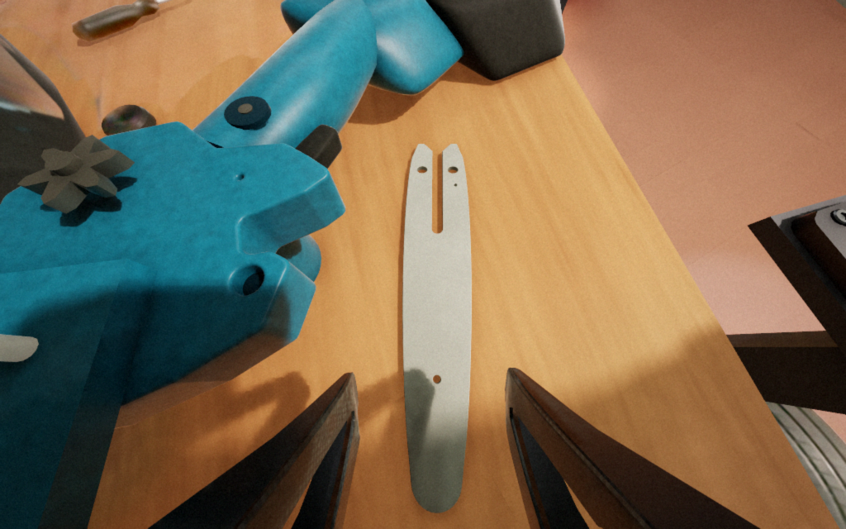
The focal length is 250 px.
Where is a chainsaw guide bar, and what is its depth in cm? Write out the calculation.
Pixel: (444, 333)
Edge pixels: (402, 328), (471, 328)
Span in pixels = 471 - 402 = 69 px
Actual span ~ 3.7 cm
Depth = focal length * actual span / span in pixels = 250 * 3.7 / 69 = 13.4 cm
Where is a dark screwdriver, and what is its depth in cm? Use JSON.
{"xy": [117, 22], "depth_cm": 21.3}
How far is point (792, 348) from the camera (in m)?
0.175
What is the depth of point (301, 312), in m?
0.075
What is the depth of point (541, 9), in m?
0.175
